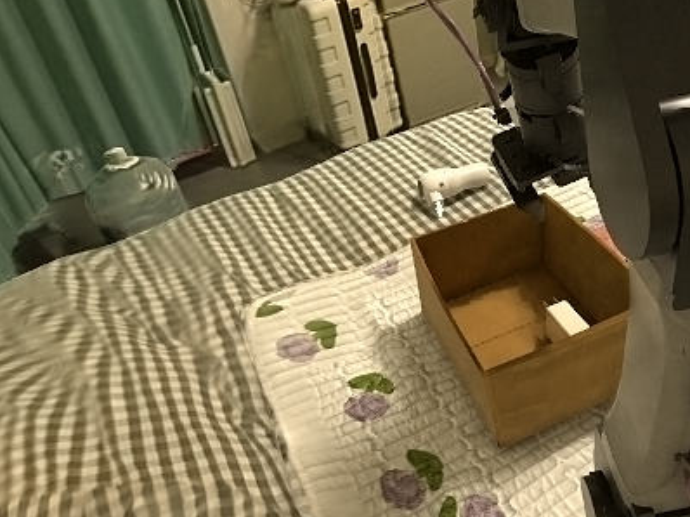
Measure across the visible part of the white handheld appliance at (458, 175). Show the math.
Physical span ≈ 9.5 cm
Endpoints: (426, 199), (476, 163)
Apparent span = √((476 − 426)² + (199 − 163)²) = 62 px
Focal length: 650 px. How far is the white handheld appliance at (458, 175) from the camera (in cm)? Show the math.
Distance = focal length × physical span ÷ apparent span = 650 × 9.5 ÷ 62 = 99.6 cm
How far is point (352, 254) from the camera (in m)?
0.895
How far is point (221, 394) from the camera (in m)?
0.701
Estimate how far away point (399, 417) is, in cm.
67.1
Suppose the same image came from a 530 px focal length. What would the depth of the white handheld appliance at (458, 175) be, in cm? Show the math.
Distance = focal length × physical span ÷ apparent span = 530 × 9.5 ÷ 62 = 81.2 cm
